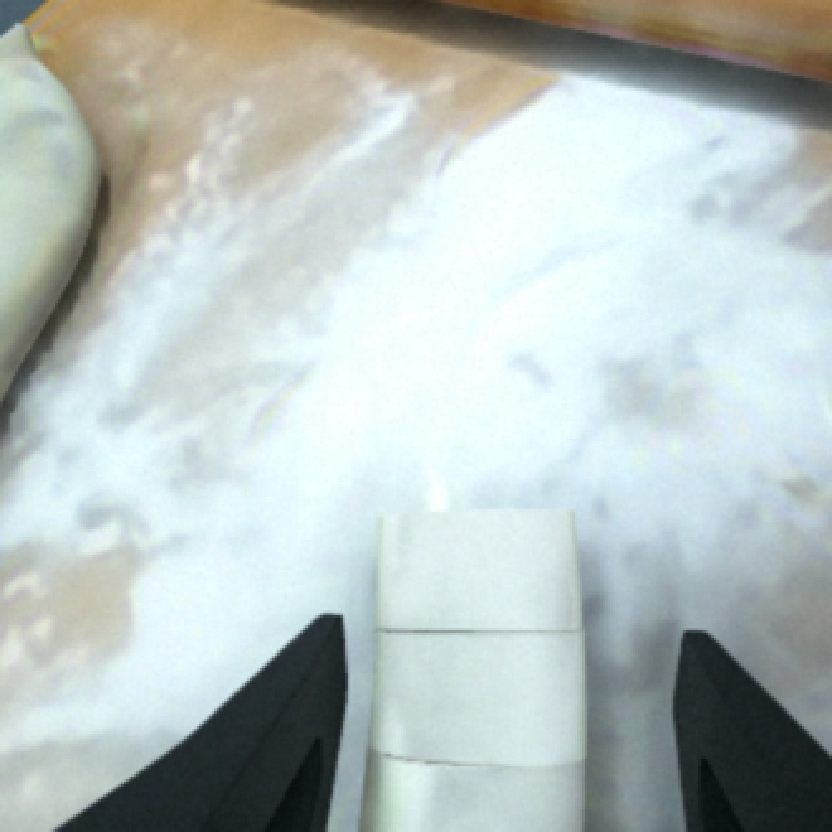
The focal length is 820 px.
> Tell me the horizontal and vertical moves to align the end effector with the surface at (394, 31). No need to be exact.
left by 3 centimeters and up by 7 centimeters
> How far sideways must you move the gripper to be aligned with the surface at (392, 351)? No need to be exact.
left by 2 centimeters
